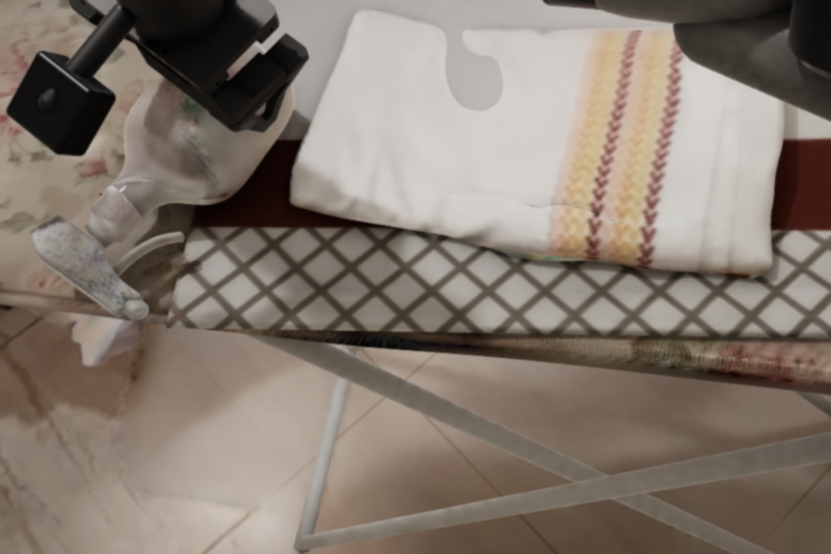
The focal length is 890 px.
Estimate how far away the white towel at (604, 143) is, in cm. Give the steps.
Physical span ≈ 33.2 cm
Edge pixels: (312, 117), (778, 159)
Span in pixels = √((778 − 312)² + (159 − 117)²) = 468 px
Distance from the camera = focal length × physical span / span in pixels = 890 × 33.2 / 468 = 63.1 cm
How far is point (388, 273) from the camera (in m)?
0.609
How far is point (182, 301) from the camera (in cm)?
60.8
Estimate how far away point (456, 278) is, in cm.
60.4
